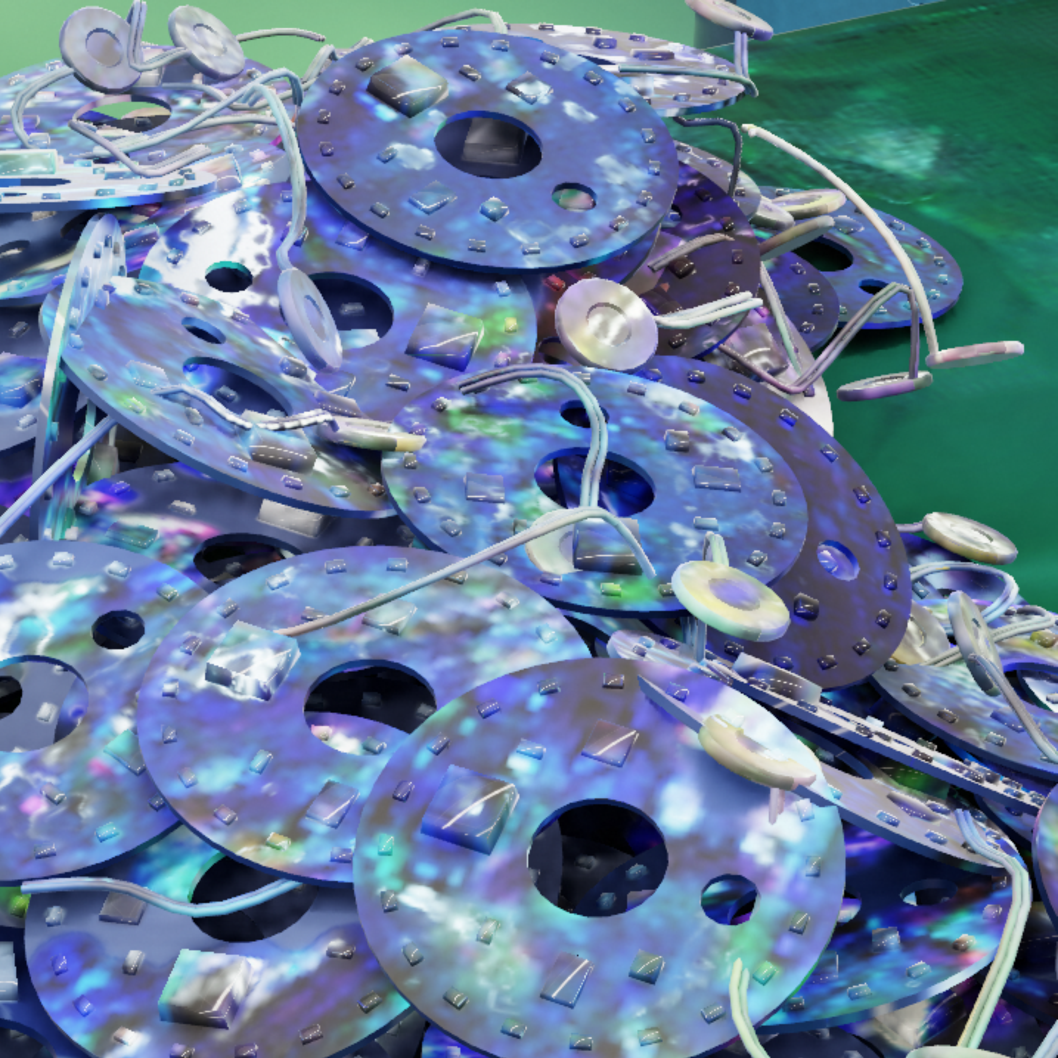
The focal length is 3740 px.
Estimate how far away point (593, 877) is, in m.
0.477
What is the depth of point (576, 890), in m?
0.476
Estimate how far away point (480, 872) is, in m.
0.418
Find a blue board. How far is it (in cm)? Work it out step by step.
Position in the image: (586, 106)
Edges: (299, 114), (677, 190)
Span in pixels = sqrt((677 - 299)^2 + (190 - 114)^2) = 386 px
True span: about 5.5 cm
Depth = focal length * true span / span in pixels = 3740 * 5.5 / 386 = 53.3 cm
